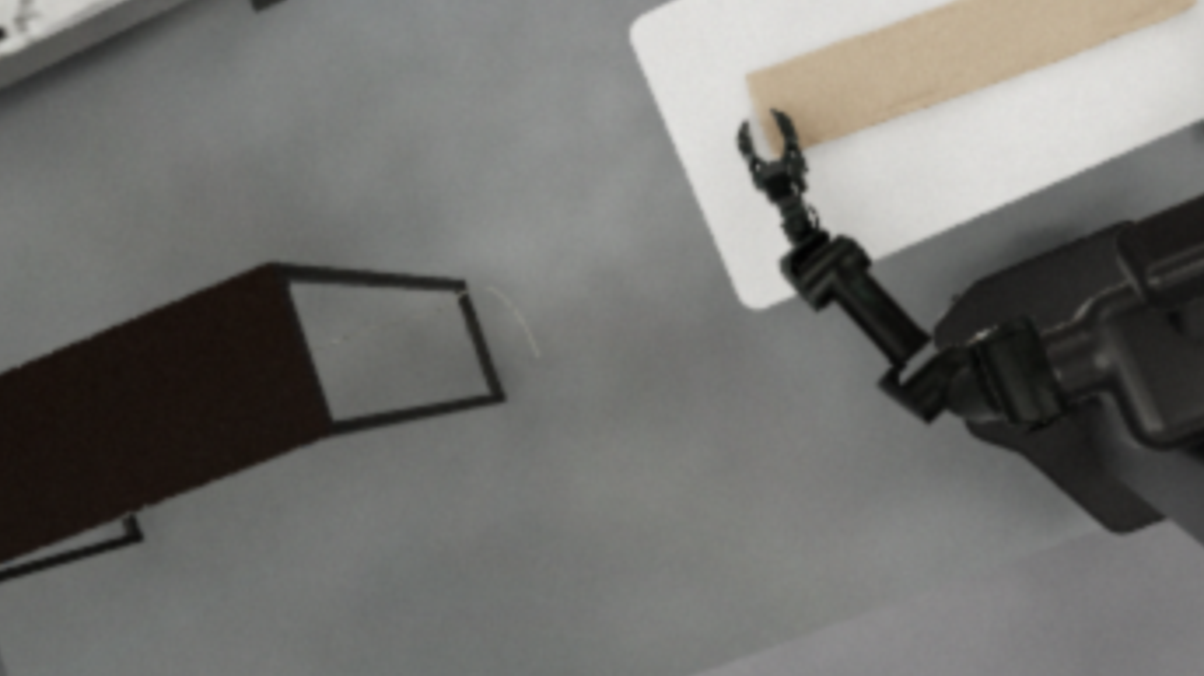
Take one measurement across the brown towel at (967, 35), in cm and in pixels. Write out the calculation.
Actual size ≈ 16.8 cm
Endpoints: (955, 0), (987, 87)
Size in the image = √((987 - 955)² + (87 - 0)²) = 93 px
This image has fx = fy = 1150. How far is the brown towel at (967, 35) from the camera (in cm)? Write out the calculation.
Distance = focal length × actual size / size in the image = 1150 × 16.8 / 93 = 207.7 cm
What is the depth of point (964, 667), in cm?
276.9
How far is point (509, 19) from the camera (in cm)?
303.7
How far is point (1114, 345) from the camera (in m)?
1.454
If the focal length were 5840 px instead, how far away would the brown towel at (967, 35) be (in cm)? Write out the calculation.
Distance = focal length × actual size / size in the image = 5840 × 16.8 / 93 = 1055.0 cm
